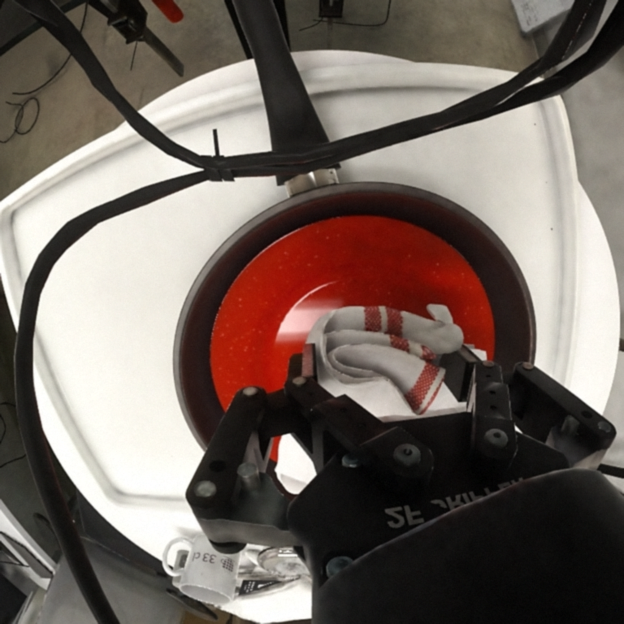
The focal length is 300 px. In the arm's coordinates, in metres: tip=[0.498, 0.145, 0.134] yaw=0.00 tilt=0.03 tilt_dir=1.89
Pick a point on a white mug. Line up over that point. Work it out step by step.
White mug: pixel (208, 568)
Spot straight below the gripper: (353, 307)
Error right in the image ≈ -0.201 m
Error up in the image ≈ -0.357 m
Image right, in the arm's axes = (cos(yaw), sin(yaw)) = (cos(0.00), sin(0.00)) = (1.000, 0.000)
Image up, in the arm's axes = (-sin(yaw), cos(yaw)) = (0.000, 1.000)
Move = error right × image right + error up × image up = -0.201 × (1.000, 0.000) + (-0.357) × (0.000, 1.000) = (-0.201, -0.357) m
Target = tip + move = (0.498, 0.145) + (-0.201, -0.357) = (0.297, -0.212) m
Length of the move = √((-0.201)² + (-0.357)²) = 0.410 m
Lined up before the move (within 0.02 m)? 0.410 ≥ 0.02, so no
